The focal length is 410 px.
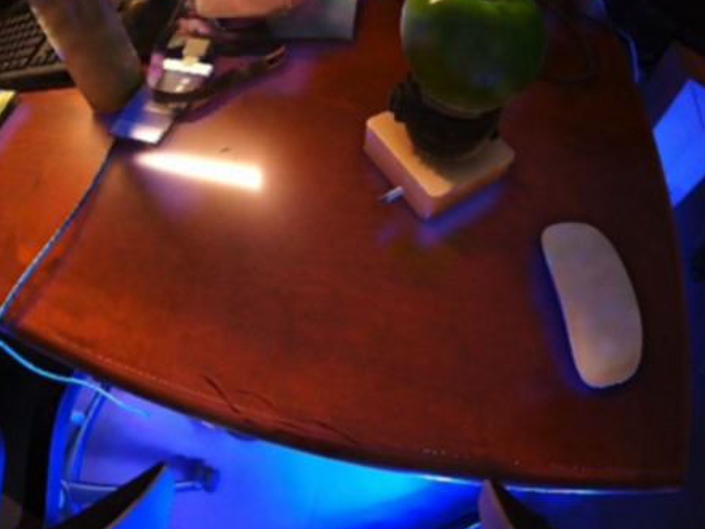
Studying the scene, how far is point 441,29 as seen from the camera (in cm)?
15.9

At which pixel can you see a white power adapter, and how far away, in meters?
(383,141), 0.255 meters

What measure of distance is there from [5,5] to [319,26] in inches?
23.72

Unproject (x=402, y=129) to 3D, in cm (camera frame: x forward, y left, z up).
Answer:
(26.0, -3.4, 9.0)

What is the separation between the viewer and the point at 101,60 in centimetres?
27.1

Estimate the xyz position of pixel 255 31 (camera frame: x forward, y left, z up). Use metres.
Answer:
(0.335, 0.092, 0.221)

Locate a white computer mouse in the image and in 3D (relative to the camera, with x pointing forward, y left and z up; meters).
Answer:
(598, 355), at (0.208, -0.146, -0.054)

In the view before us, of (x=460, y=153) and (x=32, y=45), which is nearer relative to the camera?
(x=460, y=153)

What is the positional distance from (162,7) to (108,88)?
122 millimetres

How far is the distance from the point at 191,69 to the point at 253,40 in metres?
0.066

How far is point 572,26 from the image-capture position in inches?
14.21

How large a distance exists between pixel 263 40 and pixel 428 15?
0.244 meters

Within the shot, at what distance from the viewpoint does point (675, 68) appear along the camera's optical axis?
1.113ft

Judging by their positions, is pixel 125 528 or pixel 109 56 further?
pixel 109 56

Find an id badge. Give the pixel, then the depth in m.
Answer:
(136, 122), 0.305 m

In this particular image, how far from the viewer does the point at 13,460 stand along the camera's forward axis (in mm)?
440

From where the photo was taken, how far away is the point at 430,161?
0.249 m

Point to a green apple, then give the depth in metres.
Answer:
(471, 29), 0.153 metres

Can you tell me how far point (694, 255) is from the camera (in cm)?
105.9

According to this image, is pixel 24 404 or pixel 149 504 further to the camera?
pixel 24 404

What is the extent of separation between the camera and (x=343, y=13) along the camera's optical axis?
36.1 centimetres
